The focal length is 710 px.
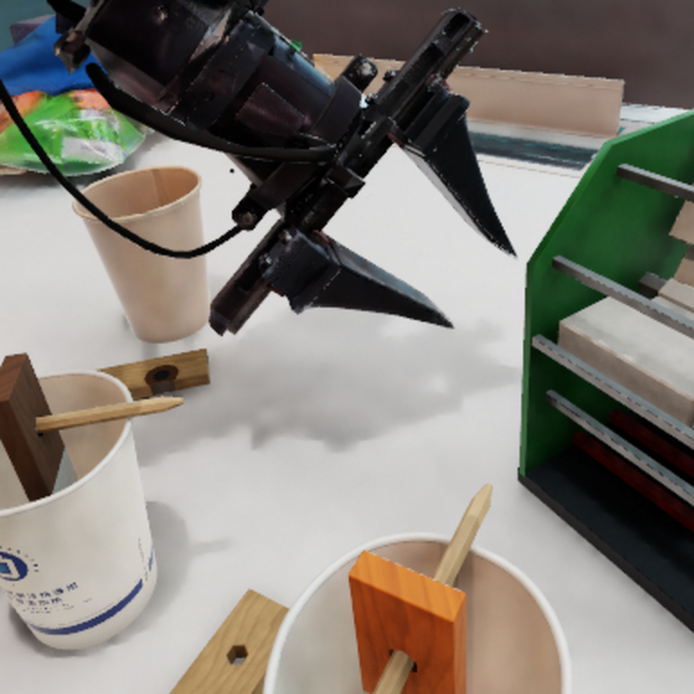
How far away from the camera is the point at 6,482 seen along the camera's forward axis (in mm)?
295

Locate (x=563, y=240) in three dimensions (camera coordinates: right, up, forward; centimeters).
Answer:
(8.1, 4.1, 26.2)

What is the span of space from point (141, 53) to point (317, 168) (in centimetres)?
7.8

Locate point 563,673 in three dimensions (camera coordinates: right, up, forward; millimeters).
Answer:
(50, -74, 174)

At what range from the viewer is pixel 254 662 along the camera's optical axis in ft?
0.883

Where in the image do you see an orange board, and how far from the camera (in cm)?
[412,605], 16.2 cm

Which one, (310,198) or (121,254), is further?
(121,254)

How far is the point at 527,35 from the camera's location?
2.266ft

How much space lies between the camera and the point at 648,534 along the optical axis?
0.959 feet

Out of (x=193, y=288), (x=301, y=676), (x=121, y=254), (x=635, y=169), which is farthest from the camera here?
(x=193, y=288)

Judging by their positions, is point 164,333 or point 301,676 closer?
point 301,676

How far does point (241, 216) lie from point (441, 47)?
110 mm

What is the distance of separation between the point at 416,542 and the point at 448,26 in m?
0.209

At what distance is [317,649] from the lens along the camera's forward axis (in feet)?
0.677

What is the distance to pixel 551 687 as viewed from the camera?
187 mm

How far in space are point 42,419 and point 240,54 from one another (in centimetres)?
15.0

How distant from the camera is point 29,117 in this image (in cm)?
67.1

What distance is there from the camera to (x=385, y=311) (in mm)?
314
